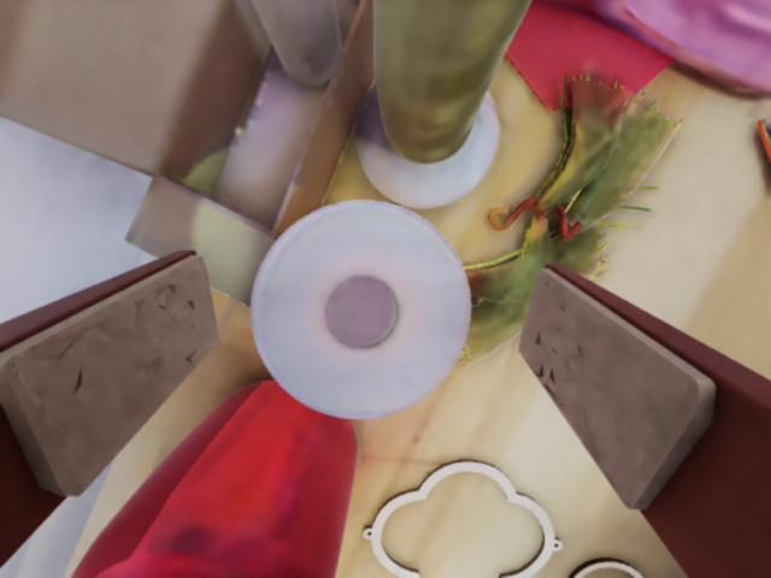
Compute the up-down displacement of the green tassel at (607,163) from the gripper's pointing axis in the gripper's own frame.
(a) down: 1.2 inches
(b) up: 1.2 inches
b
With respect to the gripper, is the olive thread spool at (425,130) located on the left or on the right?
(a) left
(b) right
b
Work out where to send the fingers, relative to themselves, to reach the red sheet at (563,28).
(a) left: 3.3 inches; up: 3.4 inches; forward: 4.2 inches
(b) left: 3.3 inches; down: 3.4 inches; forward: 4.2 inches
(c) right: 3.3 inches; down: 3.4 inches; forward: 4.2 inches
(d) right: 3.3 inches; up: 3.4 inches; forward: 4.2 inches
d
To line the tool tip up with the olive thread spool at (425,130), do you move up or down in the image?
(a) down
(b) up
b
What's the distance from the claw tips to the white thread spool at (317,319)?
0.7 inches
